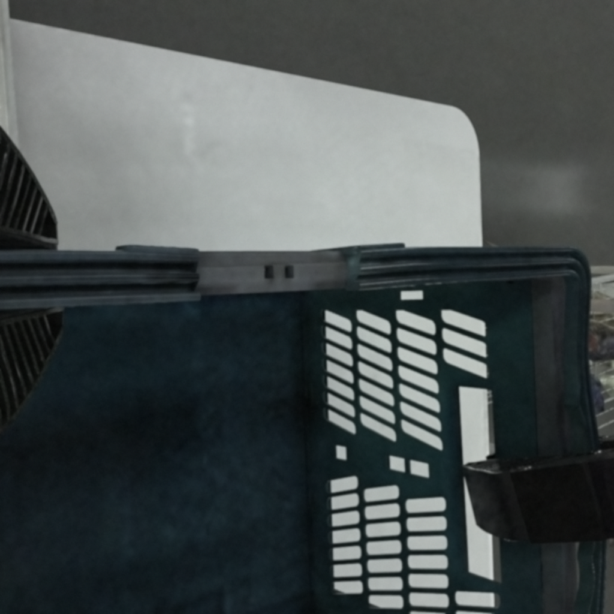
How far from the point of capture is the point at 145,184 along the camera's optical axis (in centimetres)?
45.0

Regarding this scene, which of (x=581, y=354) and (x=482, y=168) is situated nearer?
(x=581, y=354)

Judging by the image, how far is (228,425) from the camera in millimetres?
373

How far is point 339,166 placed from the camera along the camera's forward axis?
55.7 centimetres

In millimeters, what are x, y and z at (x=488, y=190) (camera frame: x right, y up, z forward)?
(475, 303, 1935)

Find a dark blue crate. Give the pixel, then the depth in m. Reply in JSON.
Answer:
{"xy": [141, 461], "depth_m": 0.341}

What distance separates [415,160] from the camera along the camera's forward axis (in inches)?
24.15

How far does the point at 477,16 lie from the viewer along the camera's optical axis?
1901 mm

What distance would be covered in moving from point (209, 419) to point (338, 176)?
0.255 m

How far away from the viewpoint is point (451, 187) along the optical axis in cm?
64.5

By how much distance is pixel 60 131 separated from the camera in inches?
16.34

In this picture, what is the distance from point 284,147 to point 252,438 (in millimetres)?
228

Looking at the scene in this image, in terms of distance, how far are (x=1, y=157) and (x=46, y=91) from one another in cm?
27.3

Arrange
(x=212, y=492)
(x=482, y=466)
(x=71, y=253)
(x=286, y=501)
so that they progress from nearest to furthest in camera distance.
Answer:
(x=71, y=253) → (x=482, y=466) → (x=212, y=492) → (x=286, y=501)

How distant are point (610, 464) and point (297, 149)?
0.342m

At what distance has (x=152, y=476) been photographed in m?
0.345

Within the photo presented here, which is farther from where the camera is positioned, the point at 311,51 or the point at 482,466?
the point at 311,51

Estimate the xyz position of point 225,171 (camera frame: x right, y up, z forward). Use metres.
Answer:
(-0.054, 0.089, 0.489)
